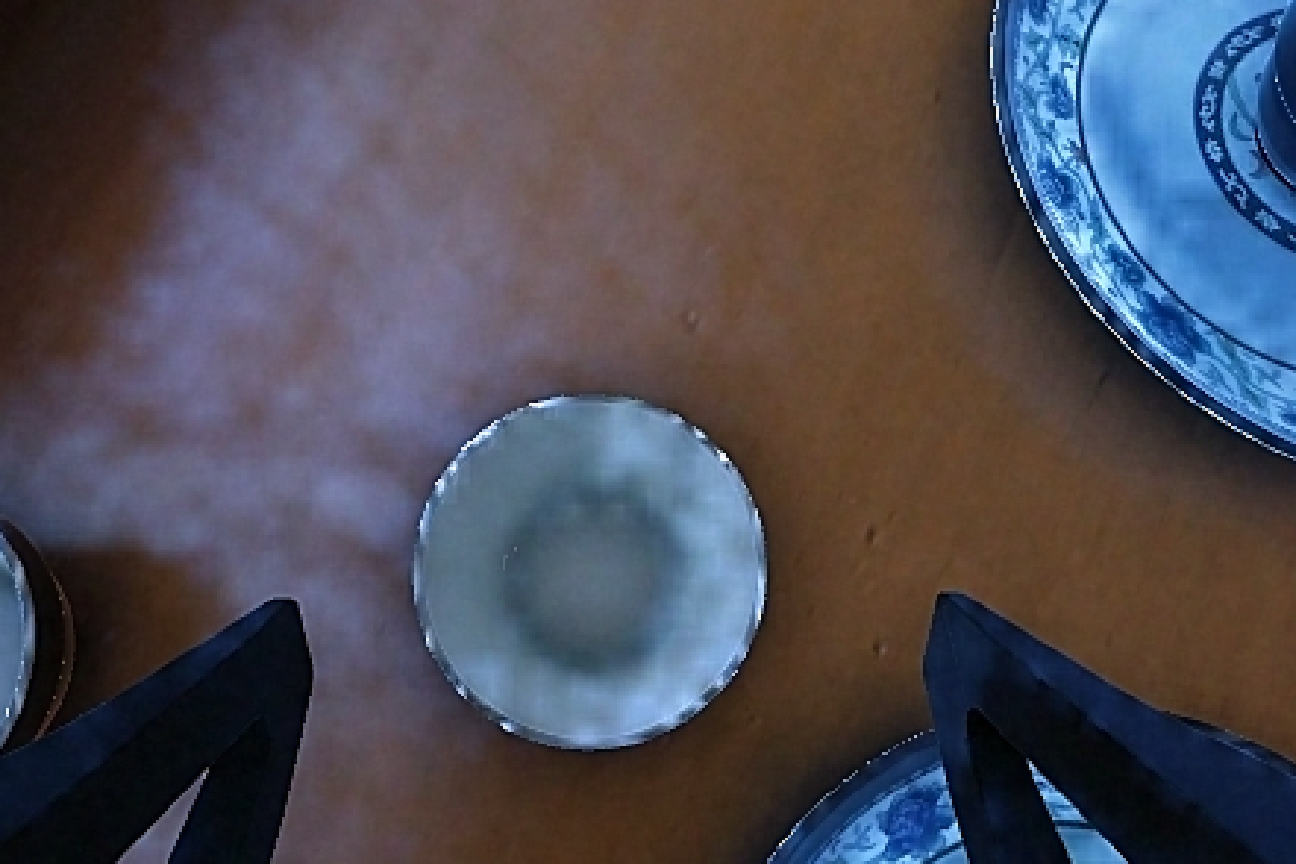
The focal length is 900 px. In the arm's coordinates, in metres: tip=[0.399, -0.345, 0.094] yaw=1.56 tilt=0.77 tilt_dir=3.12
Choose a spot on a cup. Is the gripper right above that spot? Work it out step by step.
Cup: at (583, 633)
Spot straight below the gripper: (616, 638)
Gap right in the picture ≈ -0.007 m
Gap up in the picture ≈ 0.001 m
Picture right, in the arm's axes = (cos(yaw), sin(yaw)) = (cos(1.56), sin(1.56)) = (0.011, 1.000)
Picture up, in the arm's axes = (-sin(yaw), cos(yaw)) = (-1.000, 0.011)
Move = gap right × picture right + gap up × picture up = -0.007 × (0.011, 1.000) + 0.001 × (-1.000, 0.011) = (-0.001, -0.007) m
Goal = tip + move = (0.399, -0.345) + (-0.001, -0.007) = (0.398, -0.352) m
Length of the move = √((-0.001)² + (-0.007)²) = 0.007 m
Lined up (within 0.02 m)? 0.007 < 0.02, so yes
